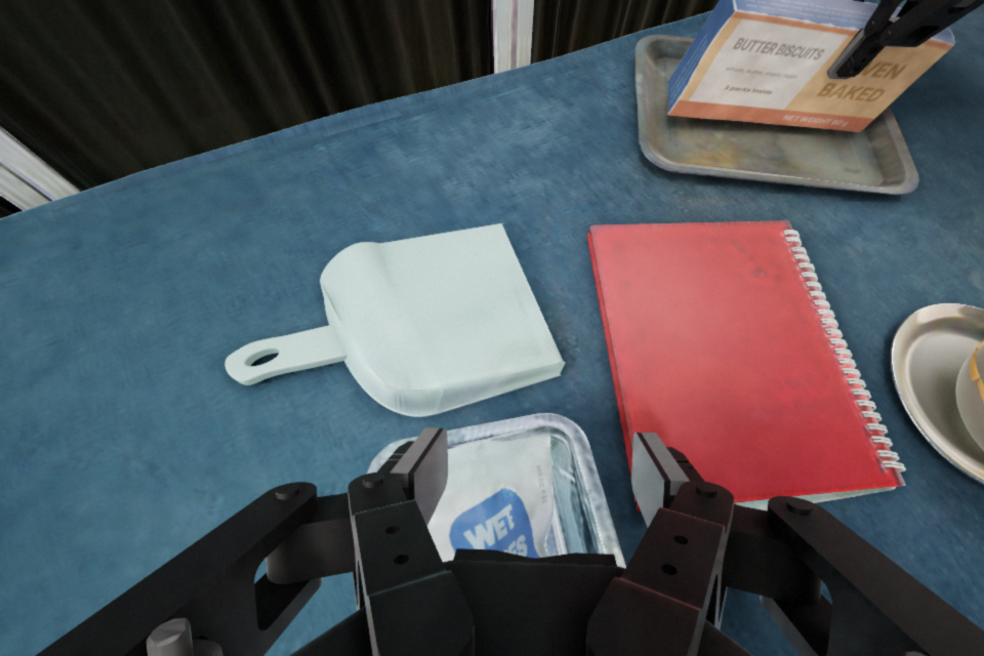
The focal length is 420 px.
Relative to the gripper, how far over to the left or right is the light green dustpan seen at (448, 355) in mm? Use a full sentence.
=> The side-to-side move that centers the gripper on the light green dustpan seen at (448, 355) is 59 millimetres left.
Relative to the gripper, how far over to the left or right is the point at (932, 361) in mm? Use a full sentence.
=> The side-to-side move that centers the gripper on the point at (932, 361) is 294 millimetres right.
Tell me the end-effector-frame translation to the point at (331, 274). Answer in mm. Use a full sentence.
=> In the end effector's own frame, reaching the point at (331, 274) takes a move of 147 millimetres left, 63 millimetres up and 149 millimetres forward.
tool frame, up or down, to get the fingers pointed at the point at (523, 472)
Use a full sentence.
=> For pointing at the point at (523, 472), the required vertical shift in the gripper's frame is down.
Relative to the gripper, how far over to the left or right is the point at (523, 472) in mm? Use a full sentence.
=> The side-to-side move that centers the gripper on the point at (523, 472) is 9 millimetres left.
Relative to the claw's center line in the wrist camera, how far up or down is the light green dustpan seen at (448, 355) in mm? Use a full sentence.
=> In the end effector frame, the vertical misalignment between the approach axis and the light green dustpan seen at (448, 355) is 12 millimetres up.
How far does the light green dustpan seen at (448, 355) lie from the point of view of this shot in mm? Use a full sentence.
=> The image puts the light green dustpan seen at (448, 355) at a depth of 269 millimetres.
